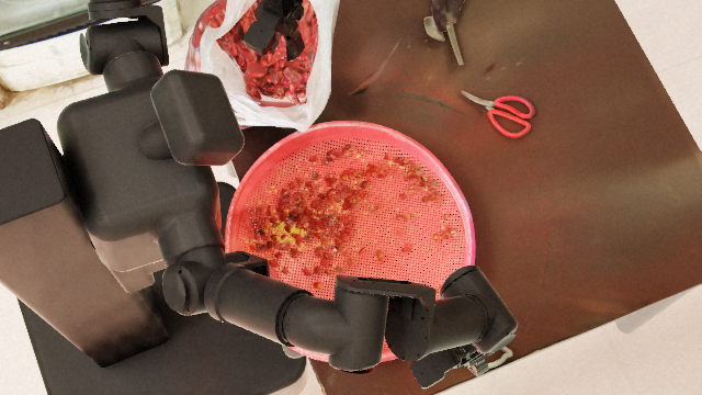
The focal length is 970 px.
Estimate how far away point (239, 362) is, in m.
2.372
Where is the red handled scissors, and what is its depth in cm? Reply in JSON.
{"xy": [490, 112], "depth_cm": 214.5}
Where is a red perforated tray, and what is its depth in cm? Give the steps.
Location: (255, 175)
Opposite edges: (226, 220), (465, 197)
Size in pixels = sqrt((465 - 226)^2 + (220 - 197)^2) = 240 px
Real size ≈ 49.7 cm
Depth = focal length * real size / size in pixels = 970 * 49.7 / 240 = 200.9 cm
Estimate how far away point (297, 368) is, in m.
2.371
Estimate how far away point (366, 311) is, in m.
1.320
